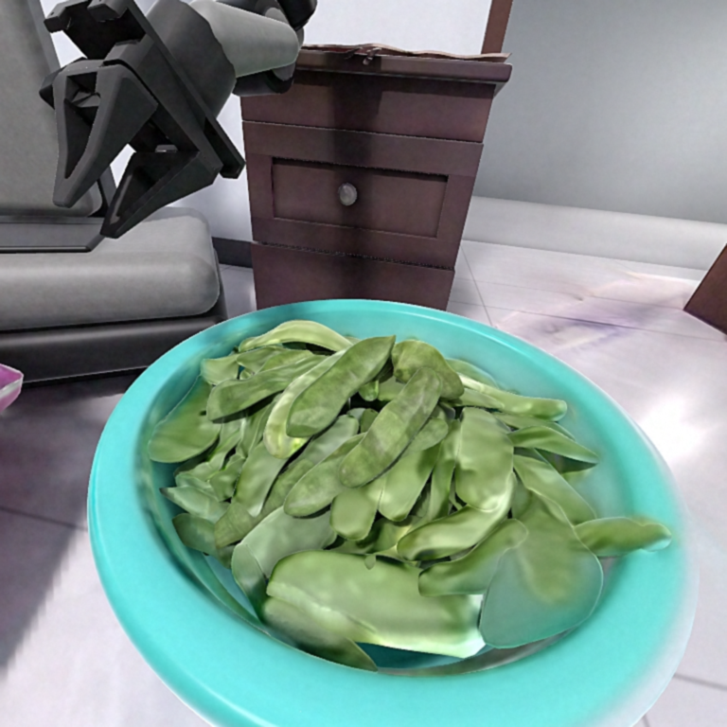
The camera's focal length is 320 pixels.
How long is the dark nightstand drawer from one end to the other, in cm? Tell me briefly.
Approximately 36.3cm.

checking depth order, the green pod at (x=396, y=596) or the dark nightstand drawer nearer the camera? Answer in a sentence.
The green pod sits closer.

